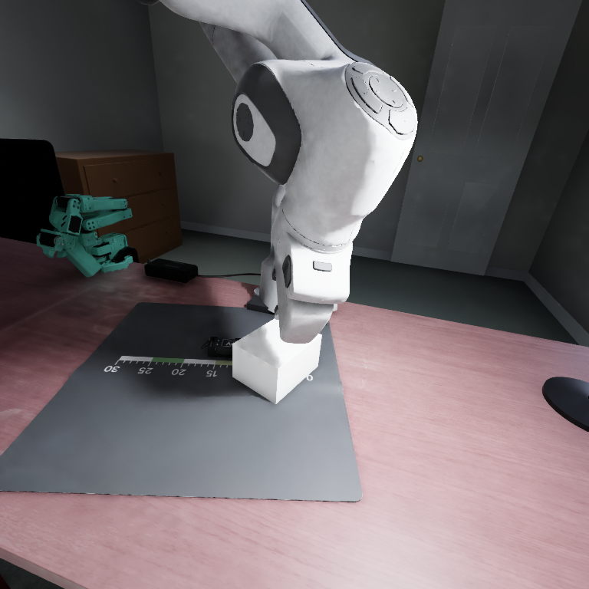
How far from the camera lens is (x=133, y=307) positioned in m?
0.658

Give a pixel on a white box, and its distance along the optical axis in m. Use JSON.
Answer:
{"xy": [264, 359], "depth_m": 0.434}

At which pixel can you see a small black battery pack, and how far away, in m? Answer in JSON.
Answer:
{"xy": [225, 345], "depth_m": 0.526}

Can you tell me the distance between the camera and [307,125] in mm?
265

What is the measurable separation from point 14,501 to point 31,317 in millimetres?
390

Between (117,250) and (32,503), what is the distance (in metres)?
0.639

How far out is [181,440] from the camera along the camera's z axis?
15.18 inches

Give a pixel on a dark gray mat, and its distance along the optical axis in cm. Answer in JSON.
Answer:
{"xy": [100, 442], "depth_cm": 37.6}

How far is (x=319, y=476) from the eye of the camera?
0.356 metres

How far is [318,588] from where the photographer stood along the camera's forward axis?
0.271 meters

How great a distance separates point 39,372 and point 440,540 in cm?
55.5

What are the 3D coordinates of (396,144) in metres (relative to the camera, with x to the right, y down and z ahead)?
(0.076, -0.113, 0.242)

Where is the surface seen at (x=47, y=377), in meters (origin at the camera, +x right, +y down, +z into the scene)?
(-0.358, 0.120, 0.467)

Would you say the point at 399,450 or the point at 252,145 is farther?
the point at 399,450

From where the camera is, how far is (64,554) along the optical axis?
281 mm

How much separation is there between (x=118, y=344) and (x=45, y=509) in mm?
267

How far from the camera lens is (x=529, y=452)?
405 millimetres

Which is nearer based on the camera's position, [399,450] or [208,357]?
[399,450]

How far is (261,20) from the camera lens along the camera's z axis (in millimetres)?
376

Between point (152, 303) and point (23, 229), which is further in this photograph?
point (23, 229)
